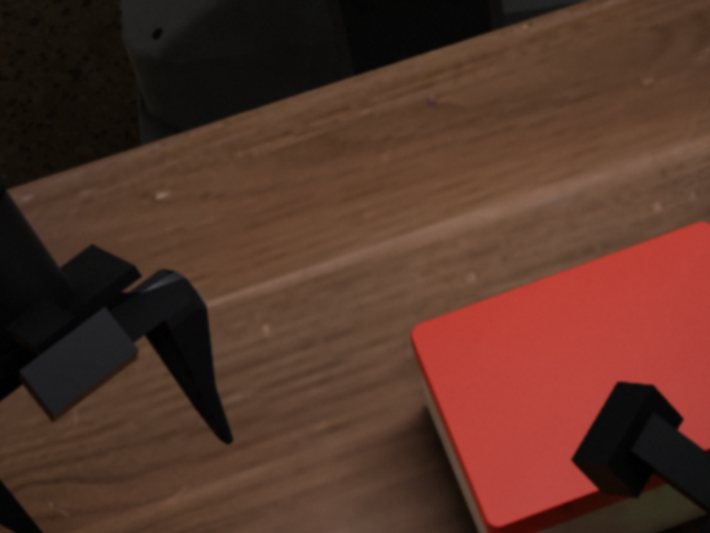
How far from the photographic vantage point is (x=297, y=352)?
1.305 meters

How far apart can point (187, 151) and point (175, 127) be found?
757 millimetres

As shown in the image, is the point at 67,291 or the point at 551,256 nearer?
the point at 67,291

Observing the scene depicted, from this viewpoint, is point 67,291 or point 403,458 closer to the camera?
point 67,291

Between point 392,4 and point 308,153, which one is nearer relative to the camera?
point 308,153

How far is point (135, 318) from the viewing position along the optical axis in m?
1.069

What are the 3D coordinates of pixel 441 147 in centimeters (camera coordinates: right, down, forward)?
(4.7, -6.4, 135.5)

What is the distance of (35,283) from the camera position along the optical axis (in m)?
1.055

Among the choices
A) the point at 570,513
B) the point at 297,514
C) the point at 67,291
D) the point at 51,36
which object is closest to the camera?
the point at 67,291

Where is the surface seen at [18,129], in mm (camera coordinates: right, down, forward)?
(-327, -133, 2442)

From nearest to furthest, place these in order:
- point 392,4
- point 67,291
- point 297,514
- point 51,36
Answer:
point 67,291, point 297,514, point 392,4, point 51,36

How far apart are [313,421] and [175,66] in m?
0.804

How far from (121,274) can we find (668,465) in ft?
0.801

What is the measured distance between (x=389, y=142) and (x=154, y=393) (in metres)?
0.190

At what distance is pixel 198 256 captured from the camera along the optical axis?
52.76 inches

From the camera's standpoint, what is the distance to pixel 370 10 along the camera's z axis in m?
1.745

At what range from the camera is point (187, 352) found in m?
1.083

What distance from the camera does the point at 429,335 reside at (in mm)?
1209

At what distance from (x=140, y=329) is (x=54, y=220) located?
0.306m

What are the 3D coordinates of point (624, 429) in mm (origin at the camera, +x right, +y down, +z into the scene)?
(113, 68, 1053)

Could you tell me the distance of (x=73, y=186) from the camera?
1371mm

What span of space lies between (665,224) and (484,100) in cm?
12.6

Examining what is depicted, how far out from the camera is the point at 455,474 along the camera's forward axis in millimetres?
1258
